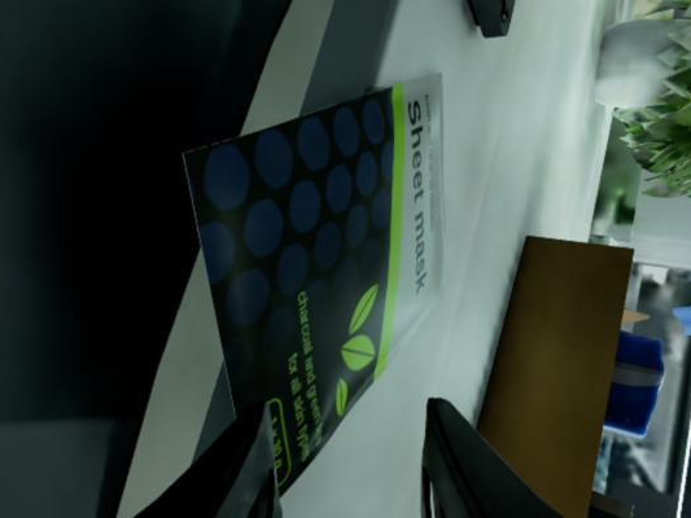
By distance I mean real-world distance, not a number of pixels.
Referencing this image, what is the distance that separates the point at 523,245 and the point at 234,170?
1.349 feet

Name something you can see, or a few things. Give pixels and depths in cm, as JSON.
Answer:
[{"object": "brown cardboard box", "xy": [536, 381], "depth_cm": 41.7}]

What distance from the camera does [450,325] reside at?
307 millimetres

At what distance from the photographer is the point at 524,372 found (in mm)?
424

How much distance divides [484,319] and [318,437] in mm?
242

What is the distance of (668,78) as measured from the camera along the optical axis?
66.1 centimetres

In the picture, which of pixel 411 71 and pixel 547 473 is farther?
pixel 547 473

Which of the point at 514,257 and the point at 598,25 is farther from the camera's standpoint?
the point at 598,25

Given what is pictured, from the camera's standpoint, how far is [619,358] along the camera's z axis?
1.556 ft

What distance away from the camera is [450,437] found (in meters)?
0.079

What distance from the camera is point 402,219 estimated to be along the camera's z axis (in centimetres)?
20.5

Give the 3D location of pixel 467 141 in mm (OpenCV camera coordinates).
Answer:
(69, -66, 279)

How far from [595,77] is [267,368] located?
33.38 inches

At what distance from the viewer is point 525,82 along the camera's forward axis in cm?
38.1

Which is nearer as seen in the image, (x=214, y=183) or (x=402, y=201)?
(x=214, y=183)

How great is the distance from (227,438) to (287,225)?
2.75 inches

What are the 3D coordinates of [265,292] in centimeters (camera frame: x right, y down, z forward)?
(-2.2, 0.9, 13.5)

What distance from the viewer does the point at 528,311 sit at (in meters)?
0.446
